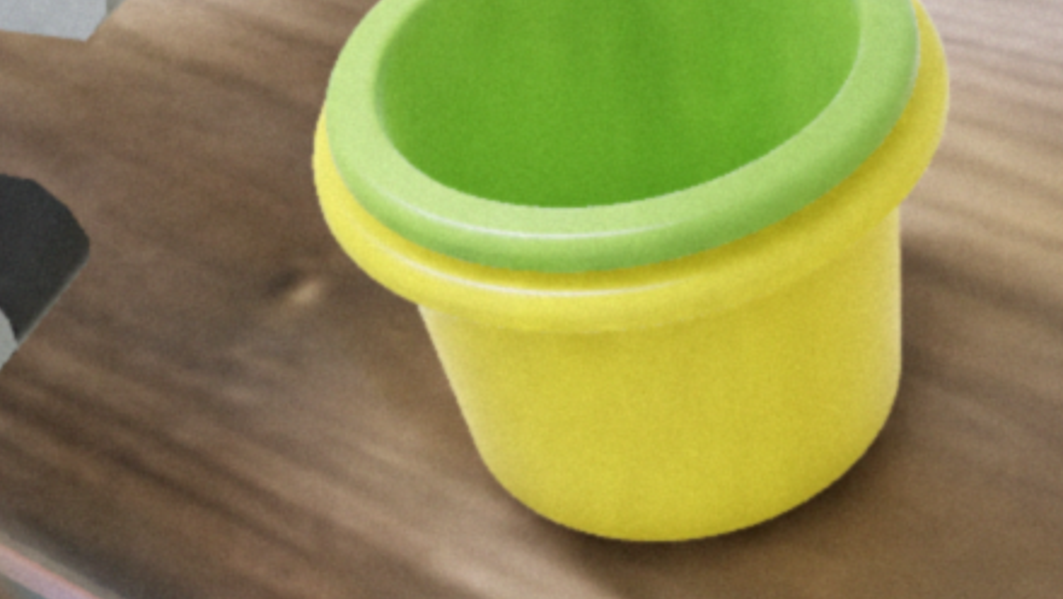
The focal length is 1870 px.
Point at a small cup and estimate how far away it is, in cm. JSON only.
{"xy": [503, 88], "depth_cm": 17.8}
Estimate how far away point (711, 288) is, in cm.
14.1
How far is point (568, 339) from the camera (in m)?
0.150
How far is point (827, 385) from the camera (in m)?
0.161
